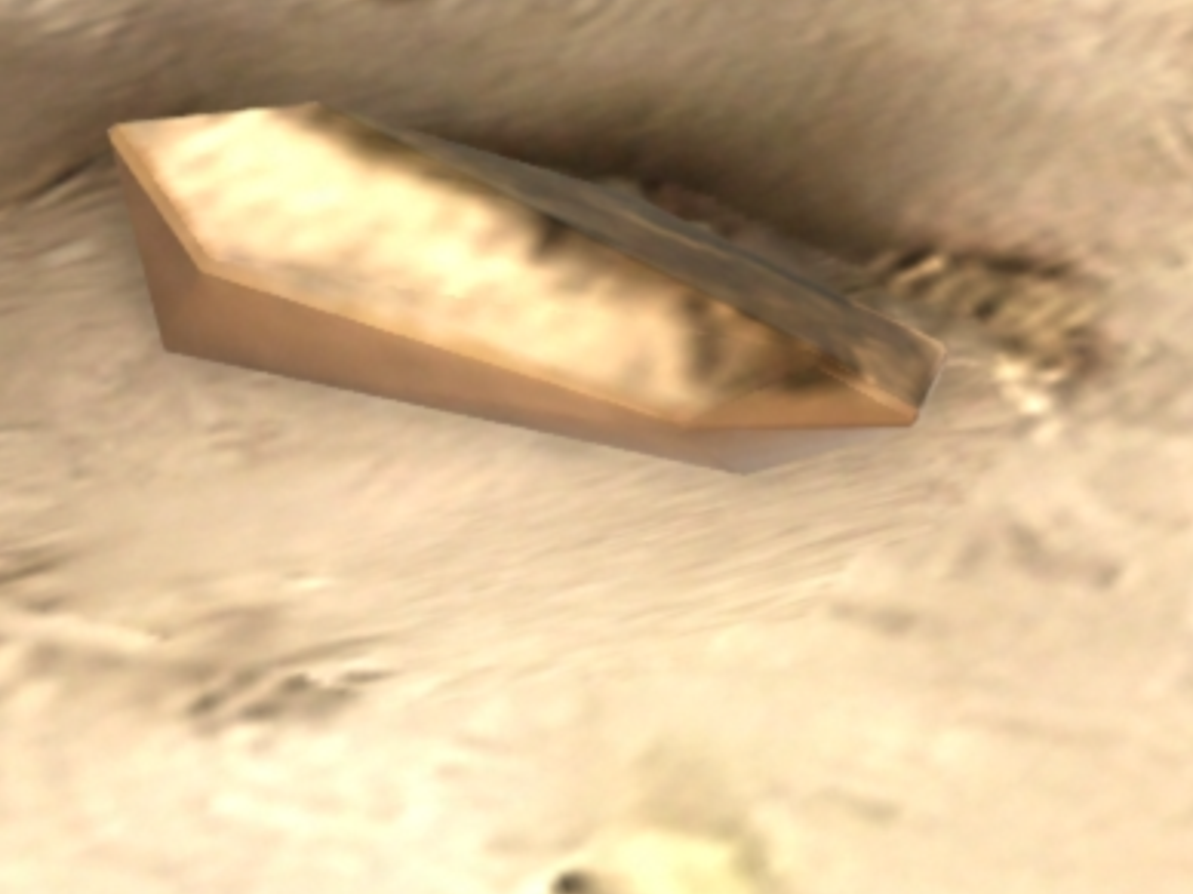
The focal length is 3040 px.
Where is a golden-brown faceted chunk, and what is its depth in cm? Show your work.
Pixel: (416, 219)
Endpoints: (126, 202), (940, 377)
Size in the image = sqrt((940 - 126)^2 + (377 - 202)^2) = 833 px
Actual size: about 21.9 cm
Depth = focal length * actual size / size in the image = 3040 * 21.9 / 833 = 79.9 cm
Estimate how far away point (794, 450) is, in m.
0.775
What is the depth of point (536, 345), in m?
0.758
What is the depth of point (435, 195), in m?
0.790
